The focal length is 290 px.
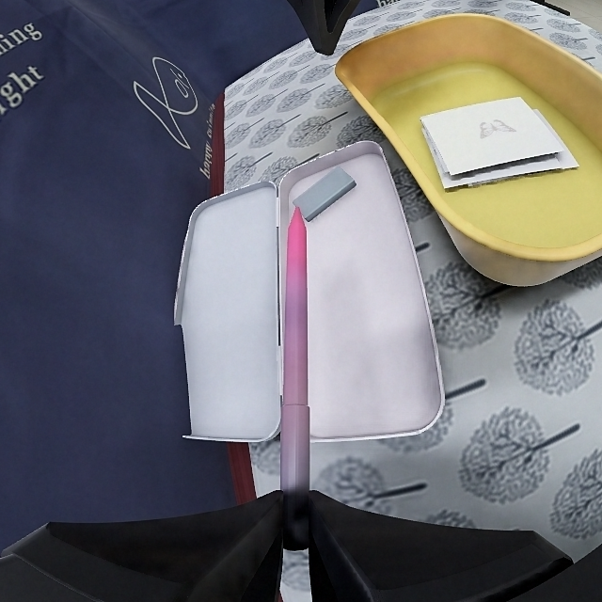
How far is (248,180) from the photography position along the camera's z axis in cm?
28.7

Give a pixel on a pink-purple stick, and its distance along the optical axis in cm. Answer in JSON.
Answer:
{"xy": [299, 368], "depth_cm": 9.6}

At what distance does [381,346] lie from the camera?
0.533 ft

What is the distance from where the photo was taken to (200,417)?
0.19m

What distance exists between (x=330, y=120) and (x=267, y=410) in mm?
270

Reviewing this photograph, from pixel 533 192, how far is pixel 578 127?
0.259 feet

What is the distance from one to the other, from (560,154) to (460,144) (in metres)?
0.08

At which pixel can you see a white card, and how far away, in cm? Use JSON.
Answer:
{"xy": [504, 136], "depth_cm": 14.8}

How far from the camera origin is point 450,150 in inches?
6.58

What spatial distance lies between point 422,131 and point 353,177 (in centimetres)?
7.0

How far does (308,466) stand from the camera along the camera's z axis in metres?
0.08

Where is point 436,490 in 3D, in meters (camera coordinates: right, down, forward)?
(0.071, 0.099, 0.121)

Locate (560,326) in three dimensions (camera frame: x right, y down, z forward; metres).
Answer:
(0.139, 0.014, 0.115)

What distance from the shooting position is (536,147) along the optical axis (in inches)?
5.26

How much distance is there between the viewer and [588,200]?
0.381ft

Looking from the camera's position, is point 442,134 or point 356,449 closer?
point 356,449

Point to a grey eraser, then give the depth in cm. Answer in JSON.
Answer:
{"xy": [314, 195], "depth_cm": 21.8}

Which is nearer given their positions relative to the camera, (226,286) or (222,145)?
(226,286)

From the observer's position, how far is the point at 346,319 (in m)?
0.18
